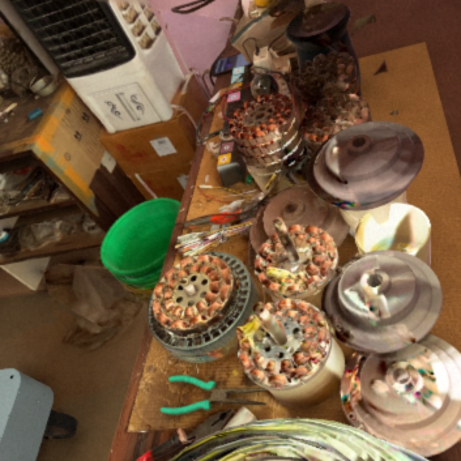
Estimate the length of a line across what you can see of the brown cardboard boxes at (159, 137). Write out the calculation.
Real size: about 42.1 cm
Edge pixels: (121, 169), (206, 99)
Apparent size = sqrt((206 - 121)^2 + (169 - 99)^2) = 110 px
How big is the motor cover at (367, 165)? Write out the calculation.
Real size: about 16.7 cm
Edge pixels: (308, 185), (422, 147)
Apparent size = sqrt((422 - 308)^2 + (185 - 147)^2) = 120 px
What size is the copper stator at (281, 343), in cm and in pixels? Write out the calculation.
Real size: about 12.1 cm
Edge pixels: (237, 346), (331, 341)
Apparent size = sqrt((331 - 237)^2 + (346 - 341)^2) = 94 px
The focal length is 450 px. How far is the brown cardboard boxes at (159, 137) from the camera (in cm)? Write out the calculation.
Depth = focal length * real size / apparent size = 450 * 42.1 / 110 = 172.2 cm
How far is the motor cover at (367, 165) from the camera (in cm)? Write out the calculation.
Depth = focal length * real size / apparent size = 450 * 16.7 / 120 = 62.6 cm
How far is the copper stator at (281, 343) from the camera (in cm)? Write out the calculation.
Depth = focal length * real size / apparent size = 450 * 12.1 / 94 = 57.9 cm
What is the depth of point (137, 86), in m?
1.43
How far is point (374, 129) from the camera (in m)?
0.64
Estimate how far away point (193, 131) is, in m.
1.62
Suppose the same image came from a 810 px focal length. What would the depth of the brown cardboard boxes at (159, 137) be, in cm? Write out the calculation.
Depth = focal length * real size / apparent size = 810 * 42.1 / 110 = 310.0 cm
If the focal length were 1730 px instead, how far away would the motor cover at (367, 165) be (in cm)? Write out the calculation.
Depth = focal length * real size / apparent size = 1730 * 16.7 / 120 = 240.8 cm
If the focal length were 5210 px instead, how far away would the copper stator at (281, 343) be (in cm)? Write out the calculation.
Depth = focal length * real size / apparent size = 5210 * 12.1 / 94 = 670.6 cm
